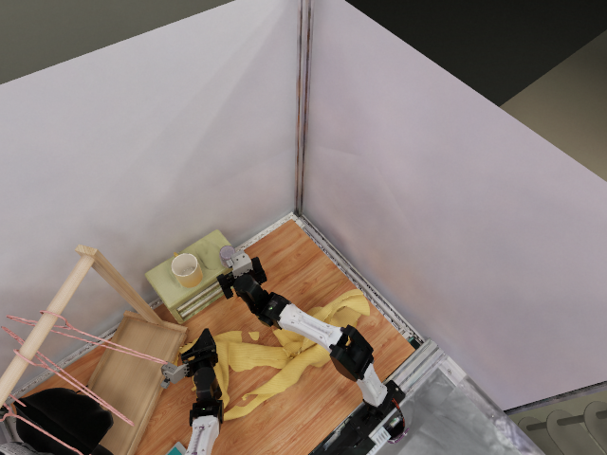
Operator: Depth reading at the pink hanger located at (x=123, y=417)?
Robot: approximately 0.95 m
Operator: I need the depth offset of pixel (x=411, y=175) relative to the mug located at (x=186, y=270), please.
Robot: approximately -0.31 m
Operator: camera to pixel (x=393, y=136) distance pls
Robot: approximately 0.99 m
